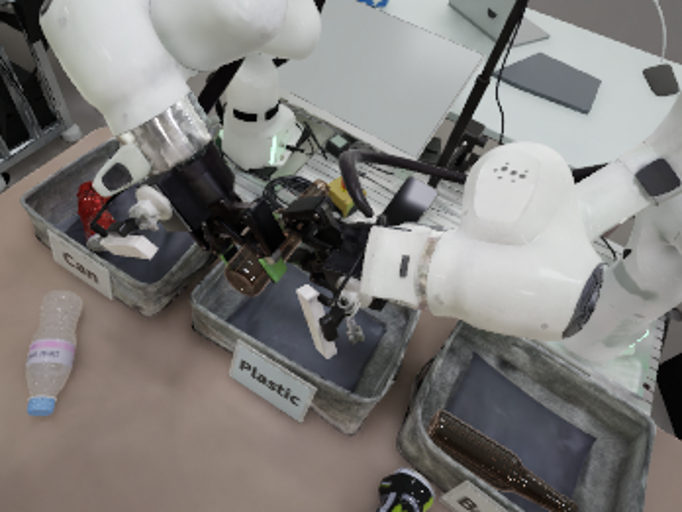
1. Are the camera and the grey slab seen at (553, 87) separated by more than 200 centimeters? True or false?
false
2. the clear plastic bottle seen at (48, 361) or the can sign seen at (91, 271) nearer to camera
the clear plastic bottle
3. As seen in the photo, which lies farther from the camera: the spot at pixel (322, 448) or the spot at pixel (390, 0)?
the spot at pixel (390, 0)
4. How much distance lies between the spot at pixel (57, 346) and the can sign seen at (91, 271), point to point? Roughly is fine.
roughly 12 centimeters
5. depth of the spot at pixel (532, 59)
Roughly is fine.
roughly 145 centimeters
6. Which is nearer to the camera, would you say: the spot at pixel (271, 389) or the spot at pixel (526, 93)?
the spot at pixel (271, 389)
